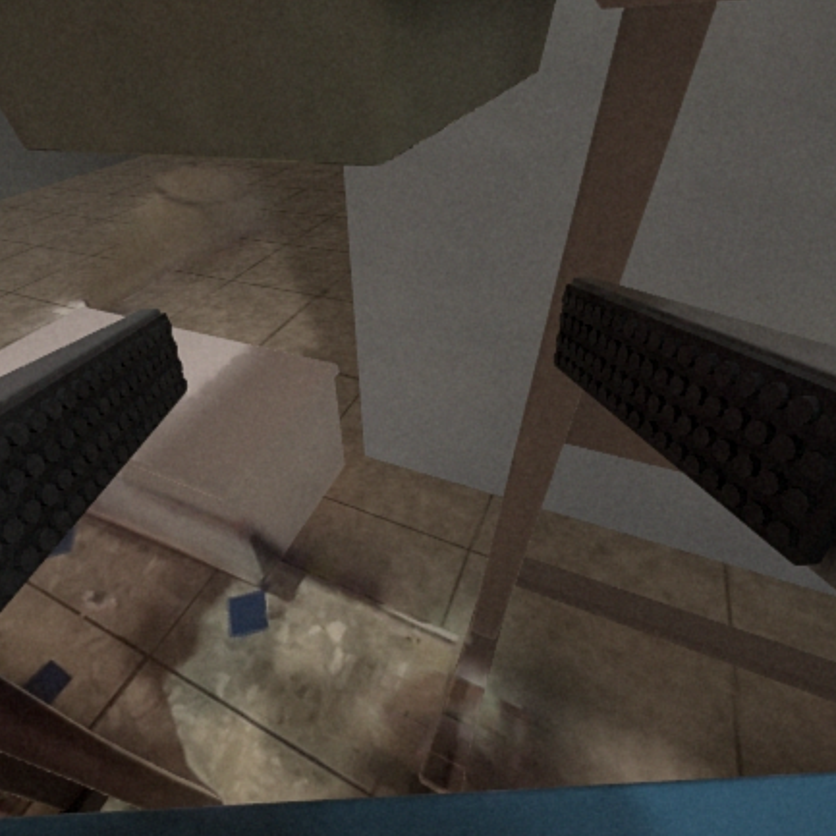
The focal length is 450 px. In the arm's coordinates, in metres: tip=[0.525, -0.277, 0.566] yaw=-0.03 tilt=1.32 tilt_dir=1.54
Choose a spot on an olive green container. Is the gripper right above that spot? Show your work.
Olive green container: pixel (275, 70)
Where the gripper would land: (391, 785)
Error right in the image ≈ -0.023 m
Error up in the image ≈ 0.073 m
Image right, in the arm's axes = (cos(yaw), sin(yaw)) = (cos(-0.03), sin(-0.03)) = (1.000, -0.030)
Image up, in the arm's axes = (-sin(yaw), cos(yaw)) = (0.030, 1.000)
Move = error right * image right + error up * image up = -0.023 * (1.000, -0.030) + 0.073 * (0.030, 1.000) = (-0.021, 0.074) m
Goal = tip + move = (0.525, -0.277) + (-0.021, 0.074) = (0.504, -0.203) m
Length of the move = sqrt((-0.021)^2 + 0.074^2) = 0.077 m
Lined up (within 0.02 m)? 0.077 >= 0.02, so no
